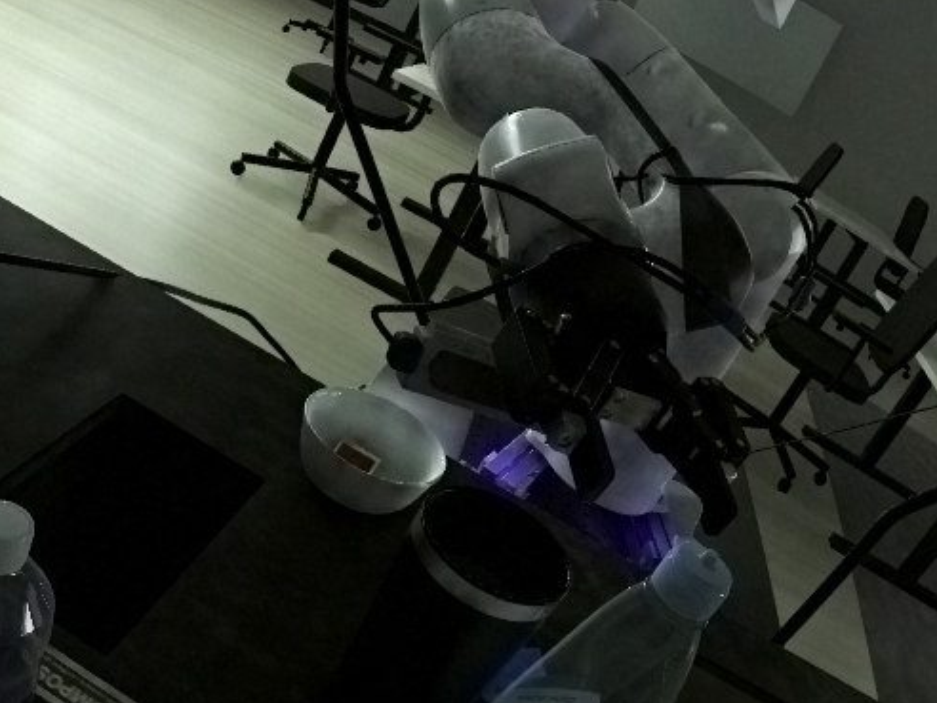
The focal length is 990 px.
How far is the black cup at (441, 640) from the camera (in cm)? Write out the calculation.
Physical size ≈ 7.7 cm
Edges: (369, 604), (500, 671)
Size in pixels = √((500 - 369)² + (671 - 604)²) = 147 px
Depth = focal length · physical size / size in pixels = 990 · 7.7 / 147 = 51.9 cm
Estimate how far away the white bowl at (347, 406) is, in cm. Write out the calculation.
Physical size ≈ 10.7 cm
Edges: (302, 421), (432, 485)
Size in pixels = √((432 - 302)² + (485 - 421)²) = 145 px
Depth = focal length · physical size / size in pixels = 990 · 10.7 / 145 = 73.1 cm
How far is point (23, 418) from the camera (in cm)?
67.5
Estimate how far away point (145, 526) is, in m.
0.903
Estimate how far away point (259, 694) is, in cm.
55.8
